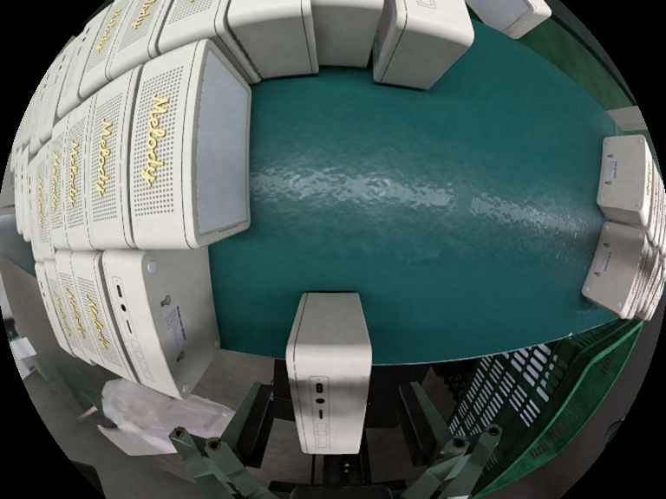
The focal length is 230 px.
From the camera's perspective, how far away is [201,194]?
12.1 centimetres

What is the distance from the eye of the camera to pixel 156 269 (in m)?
0.134

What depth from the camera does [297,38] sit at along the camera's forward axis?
0.115m

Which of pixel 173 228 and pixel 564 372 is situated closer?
pixel 173 228

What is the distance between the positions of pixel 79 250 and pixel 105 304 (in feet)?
0.190

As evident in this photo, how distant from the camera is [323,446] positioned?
15.4 centimetres

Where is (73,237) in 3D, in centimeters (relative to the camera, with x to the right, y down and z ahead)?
(-22.9, -1.0, 11.1)

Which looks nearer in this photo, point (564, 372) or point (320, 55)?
point (320, 55)

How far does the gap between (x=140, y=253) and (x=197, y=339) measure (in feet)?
0.356

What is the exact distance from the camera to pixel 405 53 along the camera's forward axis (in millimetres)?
120

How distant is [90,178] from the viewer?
10.2cm

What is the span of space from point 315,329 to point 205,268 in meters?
0.134

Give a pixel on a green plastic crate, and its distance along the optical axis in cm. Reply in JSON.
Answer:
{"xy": [513, 425], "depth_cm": 32.9}

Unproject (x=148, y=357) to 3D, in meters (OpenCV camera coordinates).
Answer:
(-0.151, 0.089, 0.134)

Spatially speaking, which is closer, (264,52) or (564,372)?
(264,52)

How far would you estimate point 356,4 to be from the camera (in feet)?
0.283

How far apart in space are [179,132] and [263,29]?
3.53 inches

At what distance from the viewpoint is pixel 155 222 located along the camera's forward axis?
0.110m
